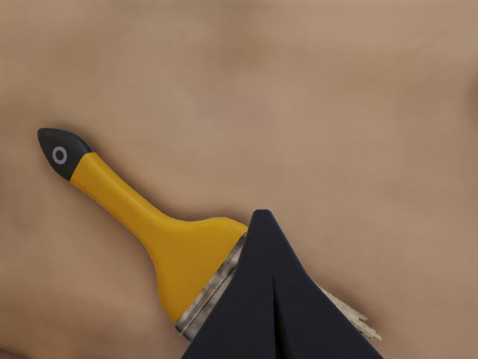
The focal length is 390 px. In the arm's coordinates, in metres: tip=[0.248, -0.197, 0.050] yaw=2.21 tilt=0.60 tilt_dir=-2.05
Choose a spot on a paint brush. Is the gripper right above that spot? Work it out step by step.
Paint brush: at (183, 247)
Going straight down, the gripper lands at: (302, 174)
Gap right in the picture: about -0.060 m
Gap up in the picture: about -0.040 m
Picture right, in the arm's axes = (cos(yaw), sin(yaw)) = (cos(2.21), sin(2.21)) = (-0.597, 0.803)
Picture up, in the arm's axes = (-sin(yaw), cos(yaw)) = (-0.803, -0.597)
Move = gap right * picture right + gap up * picture up = -0.060 * (-0.597, 0.803) + (-0.040) * (-0.803, -0.597) = (0.068, -0.024) m
Target = tip + move = (0.248, -0.197) + (0.068, -0.024) = (0.316, -0.221) m
Length of the move = sqrt(0.068^2 + (-0.024)^2) = 0.072 m
Lined up (within 0.02 m)? 0.072 >= 0.02, so no
